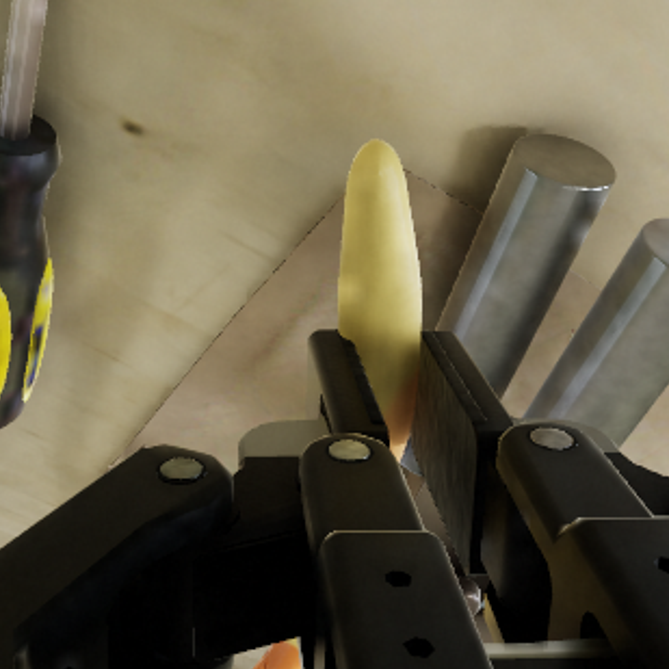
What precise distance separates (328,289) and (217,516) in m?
0.139

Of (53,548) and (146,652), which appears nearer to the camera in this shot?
(53,548)

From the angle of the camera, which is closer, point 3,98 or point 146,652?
point 146,652

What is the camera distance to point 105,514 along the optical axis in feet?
0.349

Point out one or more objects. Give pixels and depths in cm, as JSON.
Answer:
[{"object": "orange yellow wavy stick", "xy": [386, 230], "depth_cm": 14.2}]

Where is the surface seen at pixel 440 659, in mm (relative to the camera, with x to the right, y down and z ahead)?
(8, 26, 85)

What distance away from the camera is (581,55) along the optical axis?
0.680ft

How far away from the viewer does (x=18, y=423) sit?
28.3 cm

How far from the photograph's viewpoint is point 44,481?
30.4 centimetres

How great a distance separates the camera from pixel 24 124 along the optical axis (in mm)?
194

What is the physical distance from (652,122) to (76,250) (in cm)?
13.3

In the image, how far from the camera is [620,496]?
0.376 ft

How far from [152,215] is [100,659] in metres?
0.144

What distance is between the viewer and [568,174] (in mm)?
208

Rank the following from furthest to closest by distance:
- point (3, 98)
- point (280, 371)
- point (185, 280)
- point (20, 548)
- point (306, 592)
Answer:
point (280, 371) → point (185, 280) → point (3, 98) → point (306, 592) → point (20, 548)

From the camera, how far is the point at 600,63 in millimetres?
209

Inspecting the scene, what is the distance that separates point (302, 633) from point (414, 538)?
0.094ft

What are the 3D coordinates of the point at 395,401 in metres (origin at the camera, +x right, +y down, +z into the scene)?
(0.009, 0.011, 0.166)
